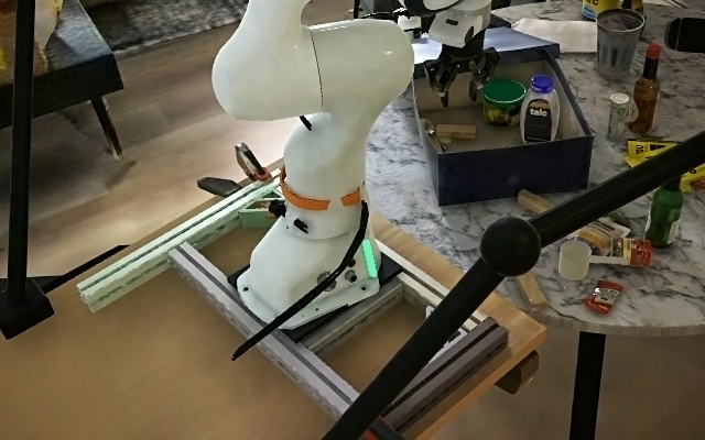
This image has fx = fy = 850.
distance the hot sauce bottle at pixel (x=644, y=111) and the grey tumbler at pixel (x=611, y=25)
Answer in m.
around 0.27 m
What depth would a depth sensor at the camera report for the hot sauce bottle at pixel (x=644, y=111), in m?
around 1.59 m
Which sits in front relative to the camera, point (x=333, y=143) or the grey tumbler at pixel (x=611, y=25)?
point (x=333, y=143)
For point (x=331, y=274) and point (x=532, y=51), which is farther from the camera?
point (x=532, y=51)
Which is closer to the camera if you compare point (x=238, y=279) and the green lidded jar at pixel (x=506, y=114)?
point (x=238, y=279)
